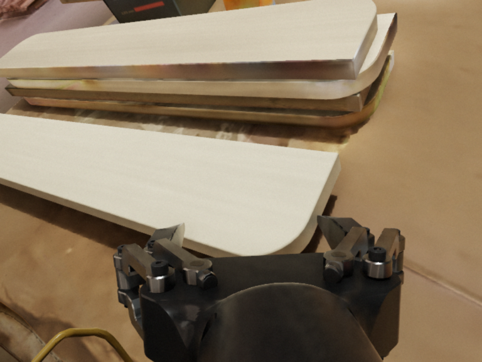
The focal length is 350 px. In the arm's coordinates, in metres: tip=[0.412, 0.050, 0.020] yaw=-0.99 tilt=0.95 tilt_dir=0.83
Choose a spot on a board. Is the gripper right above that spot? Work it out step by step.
Board: pixel (332, 44)
Where the gripper would land: (258, 233)
Offset right in the image ≈ 0.091 m
Offset up in the image ≈ 0.126 m
Image right, in the arm's axes = (cos(yaw), sin(yaw)) = (cos(-0.99), sin(-0.99)) = (0.549, -0.836)
Image up, in the arm's axes = (-sin(yaw), cos(yaw)) = (0.836, 0.549)
Move = offset right × image right + offset up × image up = 0.091 × (0.549, -0.836) + 0.126 × (0.836, 0.549) = (0.155, -0.007) m
Goal = tip + move = (0.412, 0.050) + (0.155, -0.007) = (0.567, 0.043) m
Length of the move = √(0.155² + (-0.007)²) = 0.155 m
Lined up (within 0.02 m)? 0.155 ≥ 0.02, so no
